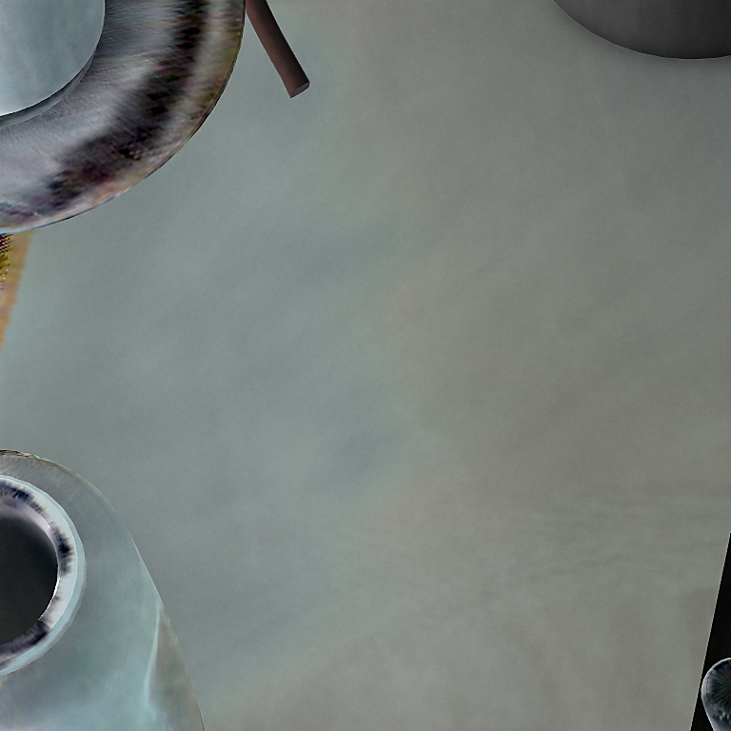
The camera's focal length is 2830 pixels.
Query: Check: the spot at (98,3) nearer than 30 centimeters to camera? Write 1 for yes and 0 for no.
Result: 0
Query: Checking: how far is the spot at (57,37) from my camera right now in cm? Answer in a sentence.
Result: The spot at (57,37) has a depth from the camera of 59.8 centimeters.
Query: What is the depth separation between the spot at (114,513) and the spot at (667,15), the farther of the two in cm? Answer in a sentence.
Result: Depth-wise, the spot at (667,15) exceeds the spot at (114,513) by 23.4 centimeters.
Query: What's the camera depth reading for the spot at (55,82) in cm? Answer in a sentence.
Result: From the viewpoint of this photo, the spot at (55,82) is 60.8 centimeters away.
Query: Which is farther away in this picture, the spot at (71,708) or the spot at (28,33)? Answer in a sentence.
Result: As for the spot at (71,708) and the spot at (28,33), the farther away is the spot at (28,33).
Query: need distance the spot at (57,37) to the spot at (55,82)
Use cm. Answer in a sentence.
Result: The Euclidean distance from the spot at (57,37) to the spot at (55,82) measures 1.3 centimeters.
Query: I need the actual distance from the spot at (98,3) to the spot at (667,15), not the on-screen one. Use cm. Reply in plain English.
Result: Straight-line distance, the spot at (98,3) to the spot at (667,15): 19.6 centimeters.
